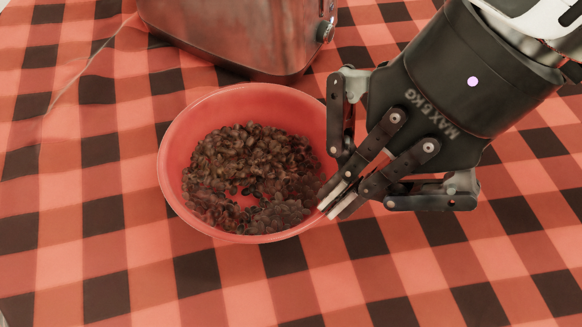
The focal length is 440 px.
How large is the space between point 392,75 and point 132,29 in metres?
0.418

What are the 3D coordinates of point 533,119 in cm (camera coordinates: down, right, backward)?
(-5.2, 28.6, -51.5)

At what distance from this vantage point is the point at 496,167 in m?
0.477

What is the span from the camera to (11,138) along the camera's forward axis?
1.567 feet

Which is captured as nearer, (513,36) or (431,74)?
(513,36)

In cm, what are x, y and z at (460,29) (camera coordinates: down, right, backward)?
(-6.6, 8.3, -21.4)

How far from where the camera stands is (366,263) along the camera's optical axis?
414 millimetres

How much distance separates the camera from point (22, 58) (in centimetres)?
54.3

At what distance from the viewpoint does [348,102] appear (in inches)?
11.37

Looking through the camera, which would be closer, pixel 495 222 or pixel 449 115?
pixel 449 115

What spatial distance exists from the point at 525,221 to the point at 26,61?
1.983 ft

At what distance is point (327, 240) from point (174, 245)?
0.147 m

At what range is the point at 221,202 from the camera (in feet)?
1.235

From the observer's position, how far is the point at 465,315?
0.391 meters

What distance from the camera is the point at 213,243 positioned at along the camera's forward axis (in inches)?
16.53

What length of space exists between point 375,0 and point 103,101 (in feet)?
1.289

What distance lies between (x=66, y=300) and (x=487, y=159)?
447mm

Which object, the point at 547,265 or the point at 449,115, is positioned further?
the point at 547,265

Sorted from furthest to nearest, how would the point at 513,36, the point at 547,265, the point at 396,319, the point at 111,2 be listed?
the point at 111,2 > the point at 547,265 > the point at 396,319 > the point at 513,36

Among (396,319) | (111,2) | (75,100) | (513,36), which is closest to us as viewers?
(513,36)

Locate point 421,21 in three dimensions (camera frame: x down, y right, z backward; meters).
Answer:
(-0.197, 0.180, -0.603)

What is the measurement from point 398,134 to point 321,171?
0.137 m

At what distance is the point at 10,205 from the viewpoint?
43.3 cm
